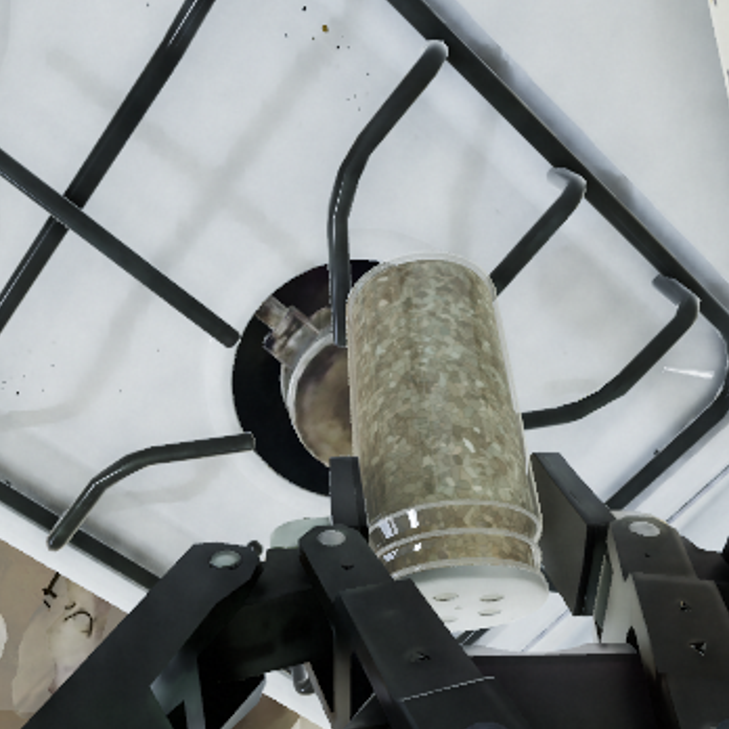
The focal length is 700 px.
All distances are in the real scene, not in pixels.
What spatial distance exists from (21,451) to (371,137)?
0.604ft

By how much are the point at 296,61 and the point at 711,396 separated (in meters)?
0.20

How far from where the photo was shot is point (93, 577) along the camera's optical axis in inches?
10.87

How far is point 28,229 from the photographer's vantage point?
0.857ft

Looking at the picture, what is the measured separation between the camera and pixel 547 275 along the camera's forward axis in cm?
28.3

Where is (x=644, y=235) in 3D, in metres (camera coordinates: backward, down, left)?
(-0.256, -0.042, -0.096)

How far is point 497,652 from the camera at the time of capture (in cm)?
9.6

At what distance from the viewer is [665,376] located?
296 mm

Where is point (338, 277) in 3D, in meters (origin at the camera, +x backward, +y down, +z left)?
(-0.223, -0.025, 0.009)

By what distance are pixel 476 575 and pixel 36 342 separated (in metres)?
0.21

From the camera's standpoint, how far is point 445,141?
266 mm

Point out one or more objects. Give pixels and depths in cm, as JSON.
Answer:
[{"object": "container", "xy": [405, 352], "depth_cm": 16.7}]

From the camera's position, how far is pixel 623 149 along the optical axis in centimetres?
24.8

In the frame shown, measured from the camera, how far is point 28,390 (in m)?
0.28
